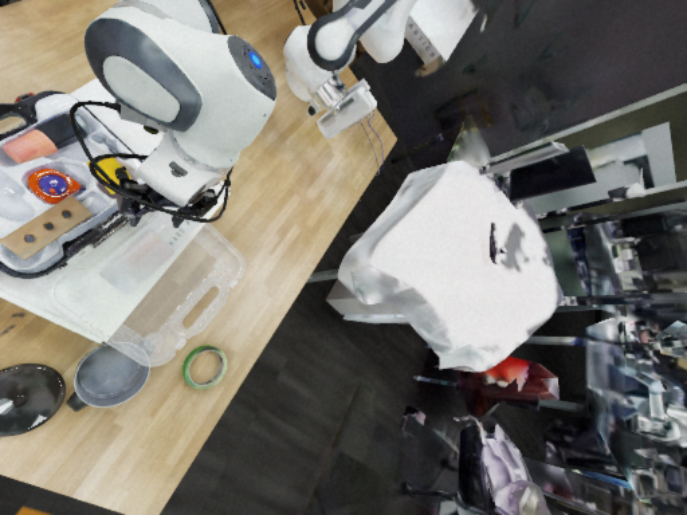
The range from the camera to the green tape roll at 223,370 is thirty inches.
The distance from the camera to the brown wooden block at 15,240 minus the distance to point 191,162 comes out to three inches.
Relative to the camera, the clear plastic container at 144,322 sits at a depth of twenty-four inches.
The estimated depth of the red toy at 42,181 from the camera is twenty inches.
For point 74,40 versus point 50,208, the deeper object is point 74,40.
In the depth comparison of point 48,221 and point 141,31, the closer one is point 141,31.
